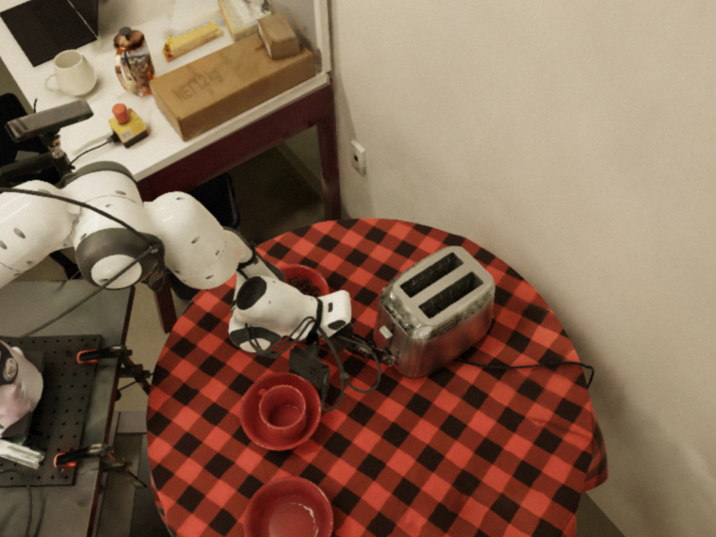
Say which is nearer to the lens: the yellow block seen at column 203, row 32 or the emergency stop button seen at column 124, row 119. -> the emergency stop button
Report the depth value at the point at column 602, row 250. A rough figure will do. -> around 1.4 metres
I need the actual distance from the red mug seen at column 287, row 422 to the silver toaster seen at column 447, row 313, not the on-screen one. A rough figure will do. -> around 0.4 metres
